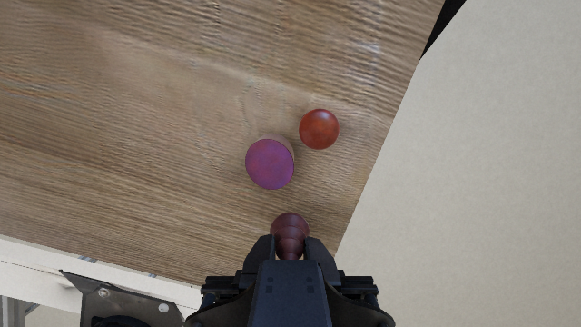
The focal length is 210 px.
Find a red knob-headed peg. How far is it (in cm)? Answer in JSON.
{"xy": [320, 128], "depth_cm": 13.9}
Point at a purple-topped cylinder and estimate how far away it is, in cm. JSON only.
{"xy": [271, 174], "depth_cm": 16.7}
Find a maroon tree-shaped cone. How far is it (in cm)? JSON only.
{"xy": [292, 245], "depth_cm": 15.4}
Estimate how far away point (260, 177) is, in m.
0.17
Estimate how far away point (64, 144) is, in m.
0.20
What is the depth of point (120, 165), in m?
0.21
